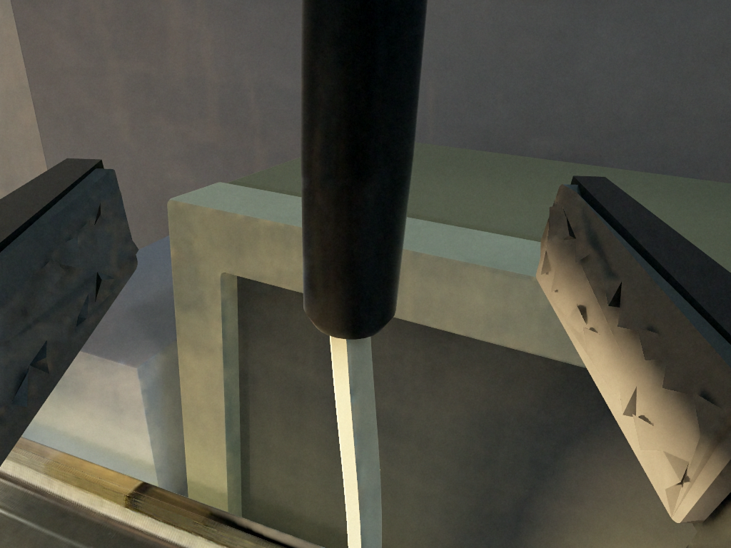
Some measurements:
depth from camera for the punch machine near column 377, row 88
approximately 9.1 centimeters
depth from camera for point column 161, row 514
approximately 29.0 centimeters
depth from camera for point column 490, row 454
approximately 26.1 centimeters
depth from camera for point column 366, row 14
approximately 8.5 centimeters
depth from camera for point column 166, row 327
approximately 37.5 centimeters
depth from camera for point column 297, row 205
approximately 27.7 centimeters
